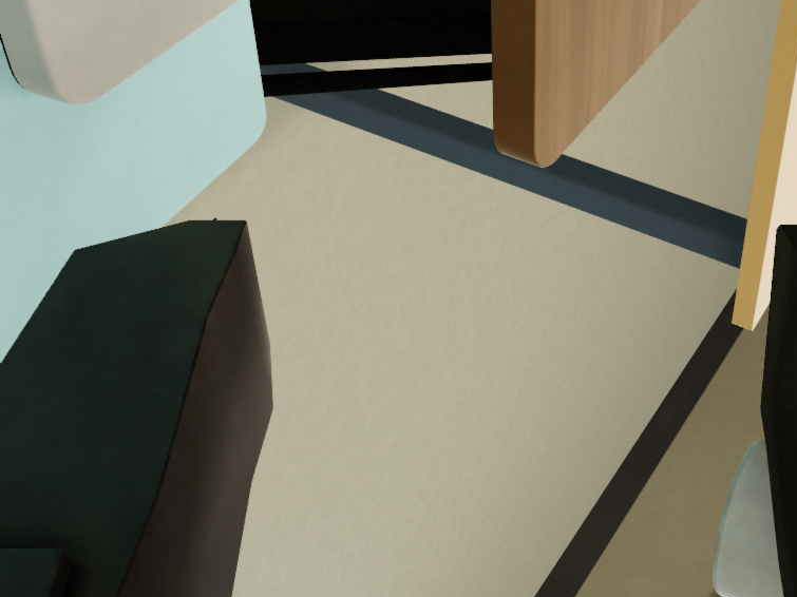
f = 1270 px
<question>What's the forward offset of the point at (x=115, y=13) from the fingertips along the tool axis, in meters? Number only.</question>
<answer>0.088</answer>
<question>Compute the lateral displacement of the point at (x=115, y=13) from the center of the fingertips. Measure in meters. Number only. Use signs: + is right.</question>
<answer>-0.066</answer>
